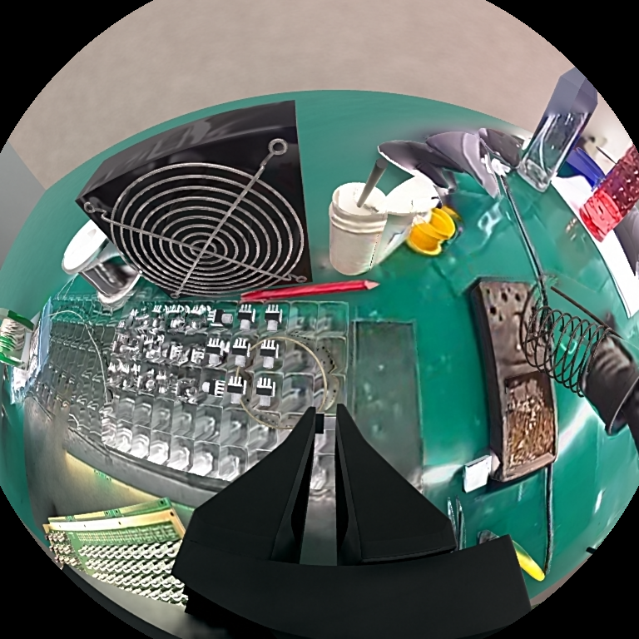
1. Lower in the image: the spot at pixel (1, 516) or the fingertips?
The spot at pixel (1, 516).
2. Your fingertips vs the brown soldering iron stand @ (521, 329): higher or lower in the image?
Lower.
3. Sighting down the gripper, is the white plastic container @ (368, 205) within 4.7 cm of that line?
No.
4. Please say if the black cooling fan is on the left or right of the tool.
Left.
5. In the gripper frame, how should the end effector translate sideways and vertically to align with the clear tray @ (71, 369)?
Left by 24.9 cm, then down by 2.2 cm.
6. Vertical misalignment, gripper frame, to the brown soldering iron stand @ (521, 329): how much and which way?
Up by 1.8 cm.
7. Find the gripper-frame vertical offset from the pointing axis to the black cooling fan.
Up by 10.4 cm.
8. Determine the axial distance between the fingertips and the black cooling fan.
4.2 cm.
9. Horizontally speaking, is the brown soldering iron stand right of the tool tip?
Yes.
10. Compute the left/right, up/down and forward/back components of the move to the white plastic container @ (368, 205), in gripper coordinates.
Right by 2.5 cm, then up by 9.4 cm, then forward by 9.1 cm.
